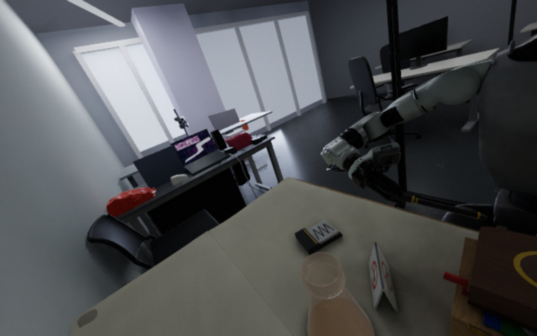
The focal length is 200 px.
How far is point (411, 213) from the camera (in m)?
0.501
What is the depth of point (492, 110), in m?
0.380
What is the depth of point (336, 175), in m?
2.295
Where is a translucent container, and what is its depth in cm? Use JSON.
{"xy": [342, 307], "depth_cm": 26.6}
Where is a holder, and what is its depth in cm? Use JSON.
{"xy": [307, 238], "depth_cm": 50.8}
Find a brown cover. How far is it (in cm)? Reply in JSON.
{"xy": [496, 274], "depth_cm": 23.6}
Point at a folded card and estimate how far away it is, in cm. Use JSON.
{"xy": [384, 279], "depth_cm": 33.5}
